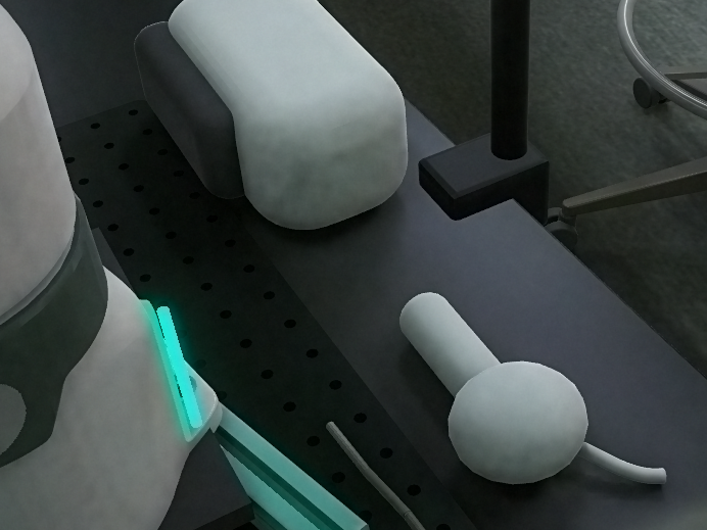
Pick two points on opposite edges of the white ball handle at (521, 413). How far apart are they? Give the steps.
Real size ≈ 5.9 cm
Edge pixels: (482, 475), (551, 368)
Apparent size = sqrt((551 - 482)^2 + (475 - 368)^2) = 127 px
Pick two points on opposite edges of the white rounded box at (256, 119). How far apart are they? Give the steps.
Real size ≈ 11.8 cm
Edge pixels: (191, 164), (362, 47)
Apparent size = sqrt((362 - 191)^2 + (164 - 47)^2) = 207 px
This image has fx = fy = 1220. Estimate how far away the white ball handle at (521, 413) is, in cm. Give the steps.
Depth = focal length * real size / apparent size = 1220 * 5.9 / 127 = 56.7 cm
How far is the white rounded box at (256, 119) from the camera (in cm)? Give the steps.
Depth = focal length * real size / apparent size = 1220 * 11.8 / 207 = 69.5 cm
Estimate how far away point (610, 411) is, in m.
0.594
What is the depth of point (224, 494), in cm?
51.1
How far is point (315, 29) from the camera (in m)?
0.709
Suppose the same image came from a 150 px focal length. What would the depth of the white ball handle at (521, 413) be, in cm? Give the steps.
Depth = focal length * real size / apparent size = 150 * 5.9 / 127 = 7.0 cm
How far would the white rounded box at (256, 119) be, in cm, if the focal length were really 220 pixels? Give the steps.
Depth = focal length * real size / apparent size = 220 * 11.8 / 207 = 12.5 cm
